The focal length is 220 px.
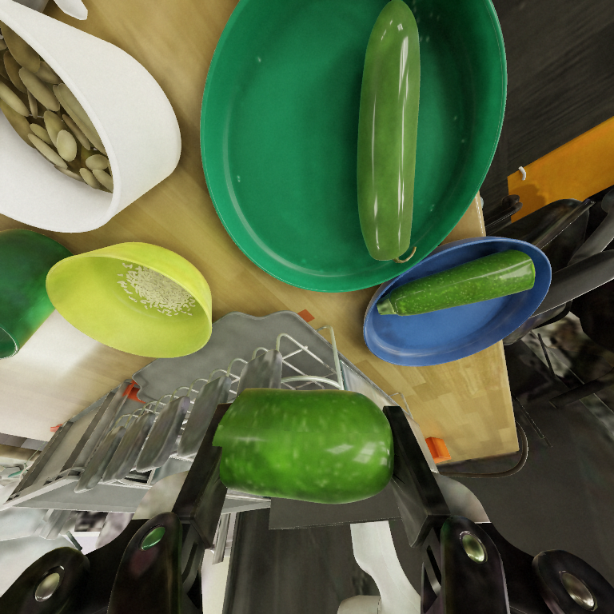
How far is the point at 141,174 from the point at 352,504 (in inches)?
18.05

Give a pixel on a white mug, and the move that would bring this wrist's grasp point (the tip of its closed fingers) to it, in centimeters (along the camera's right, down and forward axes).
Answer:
[46, 191], offset (-13.4, -10.6, 0.9)

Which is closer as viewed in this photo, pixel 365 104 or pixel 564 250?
pixel 365 104

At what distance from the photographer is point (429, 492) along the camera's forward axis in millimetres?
65

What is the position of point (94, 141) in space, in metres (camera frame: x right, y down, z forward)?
(-0.103, -0.080, 0.106)

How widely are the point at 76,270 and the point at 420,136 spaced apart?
27.7 centimetres

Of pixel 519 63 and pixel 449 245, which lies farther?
pixel 519 63

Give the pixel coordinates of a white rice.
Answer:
(162, 295)

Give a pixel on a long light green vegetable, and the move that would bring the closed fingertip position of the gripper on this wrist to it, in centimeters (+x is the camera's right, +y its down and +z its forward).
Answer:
[395,94], offset (4.2, -15.2, 0.6)

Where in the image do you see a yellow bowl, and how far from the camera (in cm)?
(76, 282), 18.4 cm

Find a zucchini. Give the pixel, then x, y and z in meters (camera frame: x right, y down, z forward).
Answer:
(444,286), at (0.125, -0.019, 0.199)

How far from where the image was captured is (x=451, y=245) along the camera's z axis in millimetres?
188

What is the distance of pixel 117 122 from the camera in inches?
3.37

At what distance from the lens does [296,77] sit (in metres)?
0.126

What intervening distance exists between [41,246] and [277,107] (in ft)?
0.692

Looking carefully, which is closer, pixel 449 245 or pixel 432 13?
pixel 432 13

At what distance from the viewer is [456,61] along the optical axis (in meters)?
0.124

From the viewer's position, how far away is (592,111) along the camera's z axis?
731mm

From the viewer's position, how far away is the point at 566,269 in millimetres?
381

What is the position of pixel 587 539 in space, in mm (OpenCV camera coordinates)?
(767, 636, 600)

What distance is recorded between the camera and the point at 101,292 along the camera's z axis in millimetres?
209

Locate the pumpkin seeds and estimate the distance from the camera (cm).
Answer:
[50,119], 10.1 cm

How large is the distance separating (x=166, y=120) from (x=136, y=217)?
8.8 centimetres
